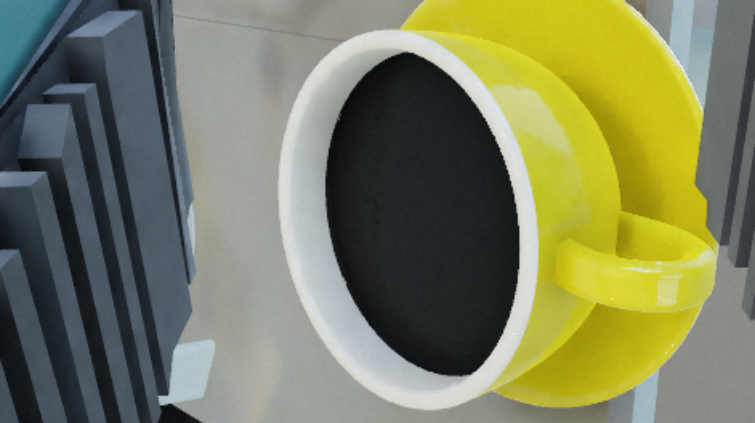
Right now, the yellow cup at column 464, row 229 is 0.194 meters from the gripper tips.
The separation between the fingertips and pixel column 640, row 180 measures 0.217 meters.
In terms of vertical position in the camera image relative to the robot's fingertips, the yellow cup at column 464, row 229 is further down.
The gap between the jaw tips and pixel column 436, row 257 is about 0.203 meters.
